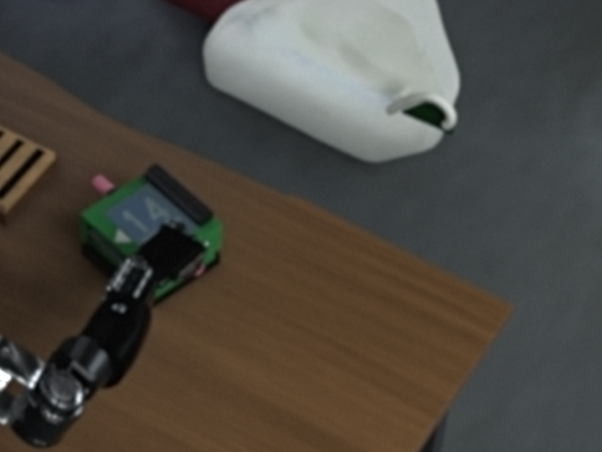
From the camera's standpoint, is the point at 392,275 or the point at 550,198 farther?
the point at 550,198

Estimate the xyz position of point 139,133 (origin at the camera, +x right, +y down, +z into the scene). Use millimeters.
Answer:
(-249, -142, 3555)

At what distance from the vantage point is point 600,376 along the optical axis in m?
4.245

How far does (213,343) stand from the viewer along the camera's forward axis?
329.8cm

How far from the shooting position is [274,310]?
3.343 meters

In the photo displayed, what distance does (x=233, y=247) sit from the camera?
3417 millimetres

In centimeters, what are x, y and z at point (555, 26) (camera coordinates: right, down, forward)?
(53.8, -42.1, 484.7)

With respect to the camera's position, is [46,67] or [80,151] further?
[46,67]

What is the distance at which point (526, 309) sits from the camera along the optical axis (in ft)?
14.238

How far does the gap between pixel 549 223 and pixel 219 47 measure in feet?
2.405

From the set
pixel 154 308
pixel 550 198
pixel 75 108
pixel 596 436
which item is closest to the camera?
pixel 154 308

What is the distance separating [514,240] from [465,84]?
426 mm

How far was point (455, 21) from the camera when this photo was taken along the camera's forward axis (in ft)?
15.873

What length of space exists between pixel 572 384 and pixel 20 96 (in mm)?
1239

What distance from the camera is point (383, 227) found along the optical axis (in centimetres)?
445.2

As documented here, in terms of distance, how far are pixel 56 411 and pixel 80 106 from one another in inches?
33.60

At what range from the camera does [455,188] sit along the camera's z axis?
4.529m
